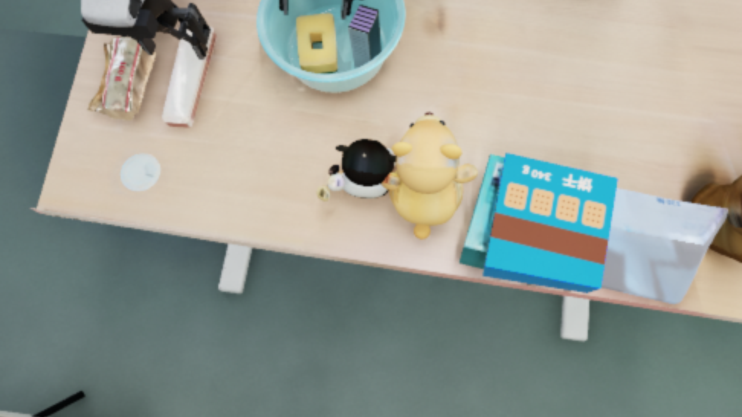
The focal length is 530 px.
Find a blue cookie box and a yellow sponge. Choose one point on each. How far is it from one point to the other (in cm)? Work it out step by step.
Blue cookie box: pixel (553, 232), depth: about 68.8 cm
Yellow sponge: pixel (312, 31), depth: about 90.4 cm
Difference in the image plane: about 49.2 cm
Depth difference = 90.4 - 68.8 = 21.6 cm
Straight-line distance = sqrt(difference in the image plane^2 + depth difference^2) = sqrt(49.2^2 + 21.6^2) = 53.7 cm
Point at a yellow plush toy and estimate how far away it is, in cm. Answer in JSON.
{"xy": [435, 181], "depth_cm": 68.1}
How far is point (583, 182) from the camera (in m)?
0.703
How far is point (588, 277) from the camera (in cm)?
67.2
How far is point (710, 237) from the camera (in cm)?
70.4
